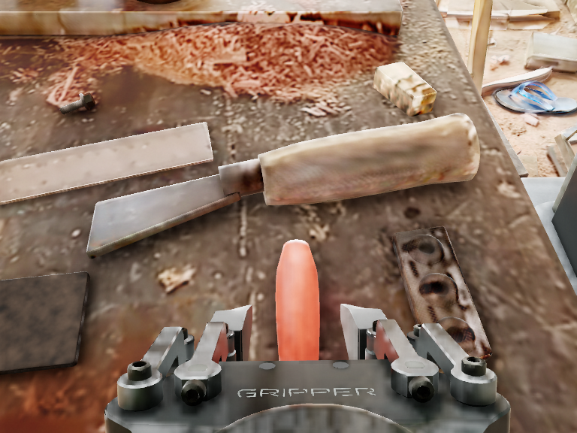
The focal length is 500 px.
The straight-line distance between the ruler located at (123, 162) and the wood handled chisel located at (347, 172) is 15 cm.
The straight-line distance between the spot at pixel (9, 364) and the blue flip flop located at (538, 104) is 183 cm.
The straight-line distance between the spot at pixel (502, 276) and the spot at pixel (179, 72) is 27 cm.
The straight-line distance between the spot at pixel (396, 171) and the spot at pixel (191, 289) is 13 cm.
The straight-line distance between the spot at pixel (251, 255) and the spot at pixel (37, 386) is 12 cm.
